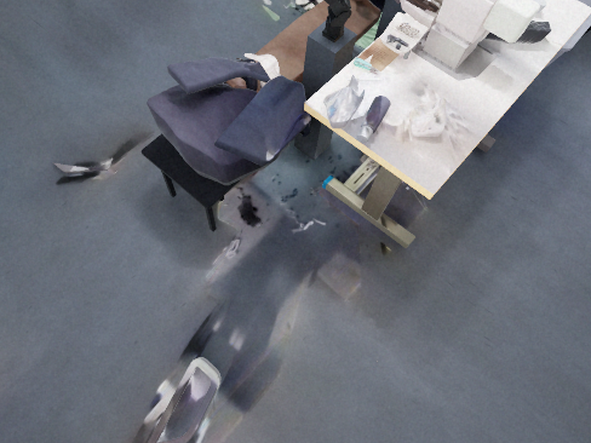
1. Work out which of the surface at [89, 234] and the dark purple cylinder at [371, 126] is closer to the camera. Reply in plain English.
The dark purple cylinder at [371, 126] is in front.
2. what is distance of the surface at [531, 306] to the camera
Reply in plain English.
Estimated at 2.15 m.
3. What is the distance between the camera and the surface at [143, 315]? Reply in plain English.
The camera is 1.97 m from the surface at [143, 315].
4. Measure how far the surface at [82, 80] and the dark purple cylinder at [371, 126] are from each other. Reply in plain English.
approx 1.87 m
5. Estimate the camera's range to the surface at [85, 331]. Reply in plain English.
About 1.92 m from the camera.
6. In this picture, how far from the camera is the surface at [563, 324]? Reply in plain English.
Around 2.12 m.
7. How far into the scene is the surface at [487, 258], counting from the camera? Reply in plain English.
I'd say 2.24 m.
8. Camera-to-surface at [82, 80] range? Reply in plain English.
Its depth is about 2.53 m.
